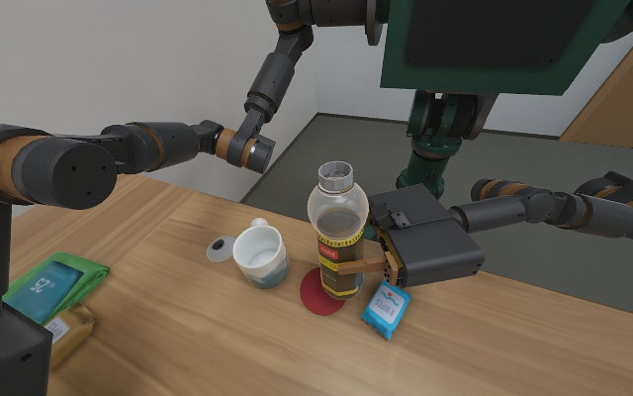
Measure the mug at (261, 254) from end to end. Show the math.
Real size: about 12.5 cm
Edges: (245, 229), (281, 283)
Apparent size = sqrt((281 - 245)^2 + (283 - 229)^2) = 65 px
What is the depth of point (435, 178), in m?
0.61
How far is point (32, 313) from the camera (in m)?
0.39
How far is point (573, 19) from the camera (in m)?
0.32
